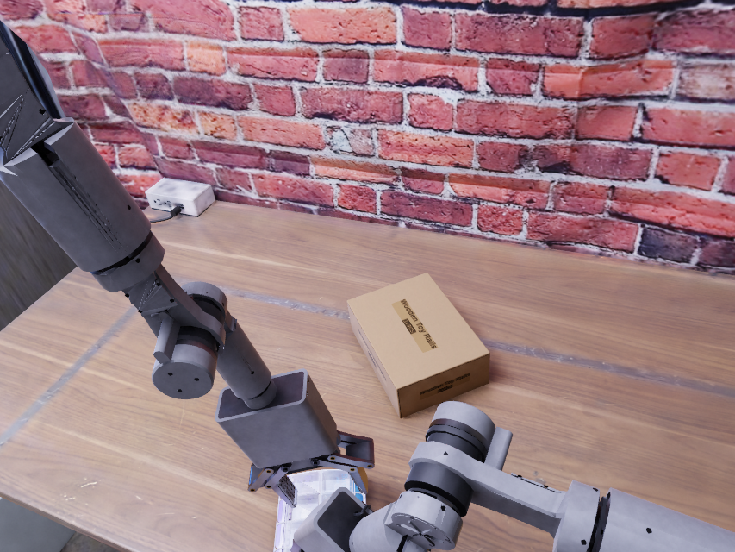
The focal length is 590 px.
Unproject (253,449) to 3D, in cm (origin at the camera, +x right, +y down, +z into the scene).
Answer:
(-11.9, 18.1, 61.0)

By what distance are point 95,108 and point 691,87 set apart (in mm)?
1189

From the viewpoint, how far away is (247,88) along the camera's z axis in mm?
1116

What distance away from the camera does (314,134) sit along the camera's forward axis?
1.13 metres

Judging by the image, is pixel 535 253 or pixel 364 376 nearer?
pixel 364 376

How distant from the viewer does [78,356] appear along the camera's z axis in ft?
3.35

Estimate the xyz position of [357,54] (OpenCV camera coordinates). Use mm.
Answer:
(-18, -383, 1015)

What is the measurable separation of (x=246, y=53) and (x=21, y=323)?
0.66 m

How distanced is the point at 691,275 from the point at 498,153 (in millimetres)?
390

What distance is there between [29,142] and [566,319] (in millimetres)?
820

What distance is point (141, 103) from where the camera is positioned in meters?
1.28

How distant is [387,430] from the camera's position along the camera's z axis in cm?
83.3

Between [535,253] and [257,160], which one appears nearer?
[535,253]

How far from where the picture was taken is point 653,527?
35.2 centimetres

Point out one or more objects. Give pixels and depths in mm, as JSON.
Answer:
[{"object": "brown cardboard box", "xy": [432, 355], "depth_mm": 840}, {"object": "small white box", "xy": [190, 203], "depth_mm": 1299}]

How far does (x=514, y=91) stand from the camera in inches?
37.01

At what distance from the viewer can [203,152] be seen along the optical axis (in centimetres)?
128.2

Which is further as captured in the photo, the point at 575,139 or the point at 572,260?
the point at 572,260
